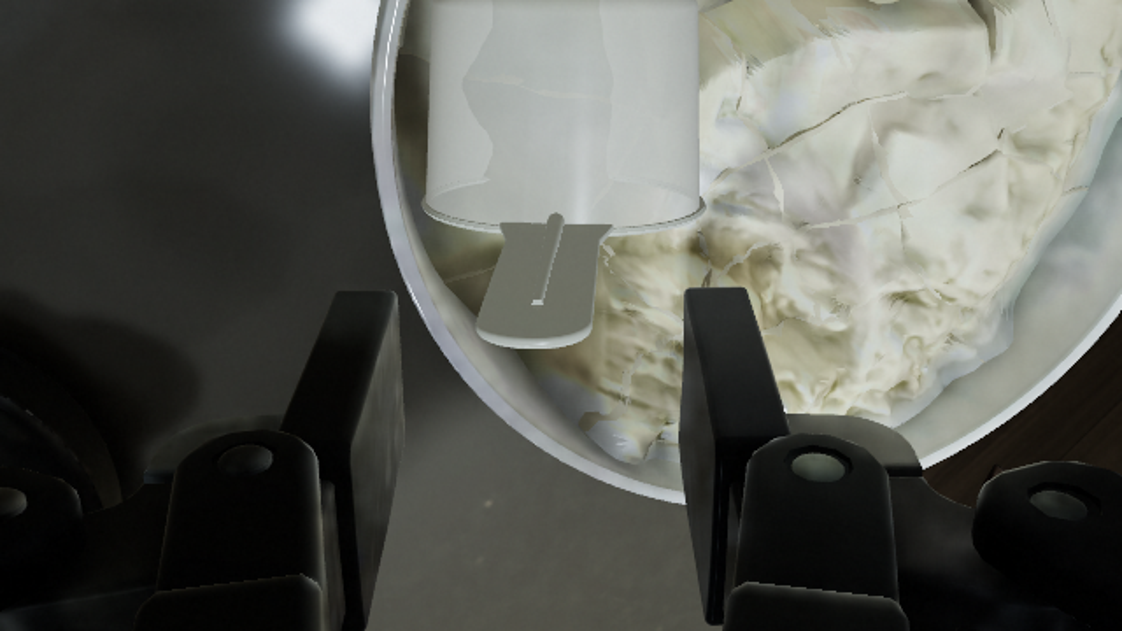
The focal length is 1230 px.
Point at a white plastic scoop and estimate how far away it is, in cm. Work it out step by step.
Pixel: (570, 149)
Edge pixels: (427, 174), (699, 174)
Span in the image = 699 − 427 = 272 px
Real span ≈ 4.5 cm
Distance from the camera = focal length × real span ÷ span in the image = 1230 × 4.5 ÷ 272 = 20.3 cm
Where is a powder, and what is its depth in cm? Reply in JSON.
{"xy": [740, 204], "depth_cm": 25.3}
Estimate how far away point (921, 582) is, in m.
0.098
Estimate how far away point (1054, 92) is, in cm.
23.8
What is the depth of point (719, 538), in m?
0.115
